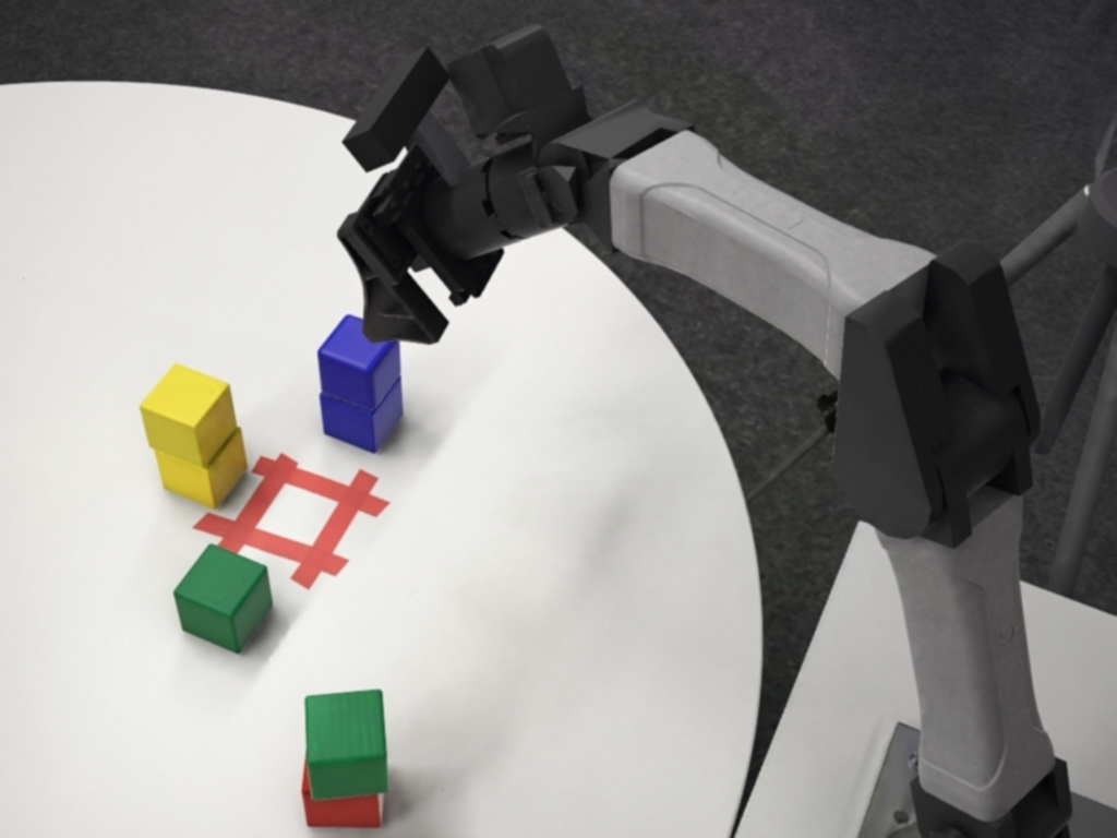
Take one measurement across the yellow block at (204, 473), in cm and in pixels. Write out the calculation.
Physical span: about 6.8 cm
Edges: (162, 485), (247, 462)
Span in pixels = sqrt((247 - 162)^2 + (485 - 462)^2) = 88 px
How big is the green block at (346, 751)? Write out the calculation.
Physical span: about 6.7 cm
Edges: (342, 691), (349, 796)
Span in pixels = sqrt((349 - 342)^2 + (796 - 691)^2) = 105 px
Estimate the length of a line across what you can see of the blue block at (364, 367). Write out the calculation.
Physical span: about 6.7 cm
Edges: (322, 343), (392, 384)
Span in pixels = sqrt((392 - 322)^2 + (384 - 343)^2) = 81 px
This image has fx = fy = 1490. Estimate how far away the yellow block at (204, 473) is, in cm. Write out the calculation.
Depth = focal length * physical span / span in pixels = 1490 * 6.8 / 88 = 115.1 cm
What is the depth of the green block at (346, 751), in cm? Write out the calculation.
Depth = focal length * physical span / span in pixels = 1490 * 6.7 / 105 = 95.1 cm
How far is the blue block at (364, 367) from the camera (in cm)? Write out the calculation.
Depth = focal length * physical span / span in pixels = 1490 * 6.7 / 81 = 123.2 cm
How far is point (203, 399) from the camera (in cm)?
111.2
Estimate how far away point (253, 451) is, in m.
1.210
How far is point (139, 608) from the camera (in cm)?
110.5
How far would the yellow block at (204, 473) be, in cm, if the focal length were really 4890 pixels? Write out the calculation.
Depth = focal length * physical span / span in pixels = 4890 * 6.8 / 88 = 377.9 cm
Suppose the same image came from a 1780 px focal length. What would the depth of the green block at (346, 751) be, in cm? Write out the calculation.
Depth = focal length * physical span / span in pixels = 1780 * 6.7 / 105 = 113.6 cm
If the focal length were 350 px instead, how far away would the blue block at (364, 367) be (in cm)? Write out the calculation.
Depth = focal length * physical span / span in pixels = 350 * 6.7 / 81 = 29.0 cm
